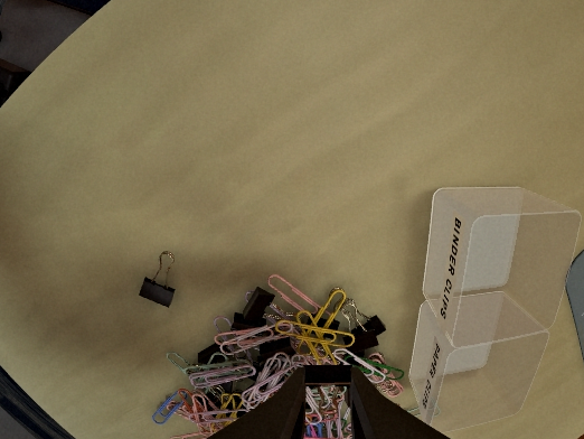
Camera distance of the clear container located at (x=465, y=313)? (in cm)

Roughly 20.1 cm from the viewpoint.

Camera distance of the point at (x=384, y=251)? (in cm)

Roughly 21.5 cm from the viewpoint.

Camera distance of the point at (x=96, y=323)? (in cm)

Roughly 23.0 cm from the viewpoint.

Camera distance of the point at (x=533, y=152)? (in cm)

Roughly 19.7 cm from the viewpoint.

Camera distance of the point at (x=412, y=349)? (in cm)

Roughly 24.2 cm from the viewpoint.

Camera distance of the point at (x=59, y=27)? (in cm)

Roughly 63.4 cm from the viewpoint.

Tell me which of the point at (x=204, y=268) and the point at (x=152, y=2) sits nearer to the lens.

Should be the point at (x=152, y=2).

